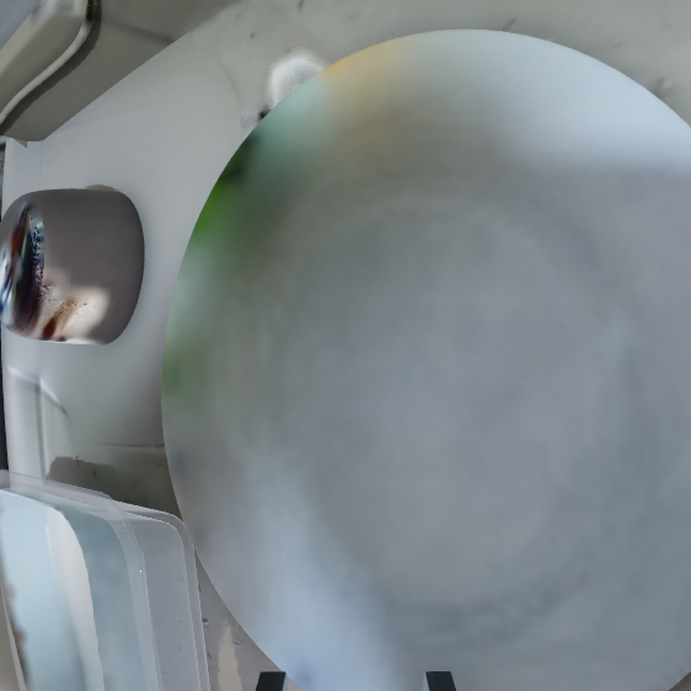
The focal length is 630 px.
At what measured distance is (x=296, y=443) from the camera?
0.812 feet

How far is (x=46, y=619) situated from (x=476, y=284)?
36.4 centimetres

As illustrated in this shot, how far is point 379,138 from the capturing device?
213 mm

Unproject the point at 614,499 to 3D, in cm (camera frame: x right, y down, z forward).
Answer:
(7.7, 4.3, 16.5)

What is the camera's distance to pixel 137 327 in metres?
0.336

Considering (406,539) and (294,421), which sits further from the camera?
(294,421)

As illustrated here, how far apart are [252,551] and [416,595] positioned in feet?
0.251

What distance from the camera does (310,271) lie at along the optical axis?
24.4 cm

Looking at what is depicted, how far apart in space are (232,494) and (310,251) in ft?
0.350

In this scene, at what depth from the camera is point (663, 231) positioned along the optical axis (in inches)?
5.97

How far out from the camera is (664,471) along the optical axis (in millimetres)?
152

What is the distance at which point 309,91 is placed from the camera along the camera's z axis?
22.8 cm

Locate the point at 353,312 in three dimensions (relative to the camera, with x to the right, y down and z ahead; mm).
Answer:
(3, -12, 230)

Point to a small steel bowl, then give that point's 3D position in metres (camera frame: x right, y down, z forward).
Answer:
(80, 253), at (-0.135, -0.050, 0.303)

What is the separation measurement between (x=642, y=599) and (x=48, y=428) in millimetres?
400

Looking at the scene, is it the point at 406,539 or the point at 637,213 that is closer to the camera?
the point at 637,213

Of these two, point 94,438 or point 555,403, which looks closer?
point 555,403

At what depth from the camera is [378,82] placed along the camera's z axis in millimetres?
209
